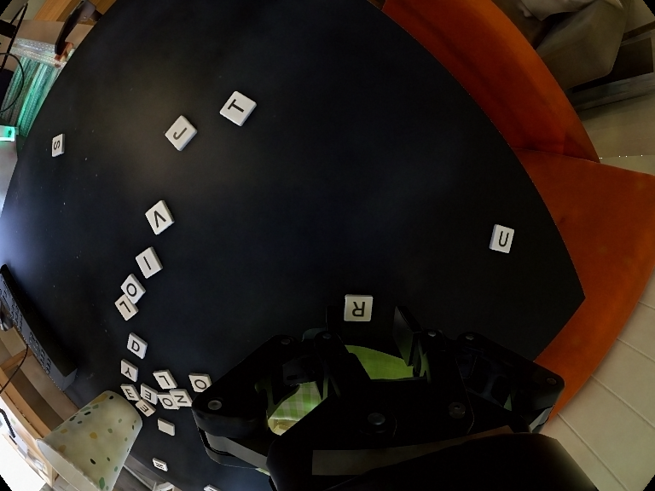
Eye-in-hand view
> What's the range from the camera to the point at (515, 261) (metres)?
0.184 m
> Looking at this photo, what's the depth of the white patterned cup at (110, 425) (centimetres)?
16.5 cm
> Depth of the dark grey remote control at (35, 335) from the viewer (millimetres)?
173 mm
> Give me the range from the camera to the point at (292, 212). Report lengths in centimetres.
17.5 cm
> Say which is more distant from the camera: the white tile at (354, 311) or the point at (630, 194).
the point at (630, 194)
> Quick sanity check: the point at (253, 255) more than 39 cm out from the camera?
no
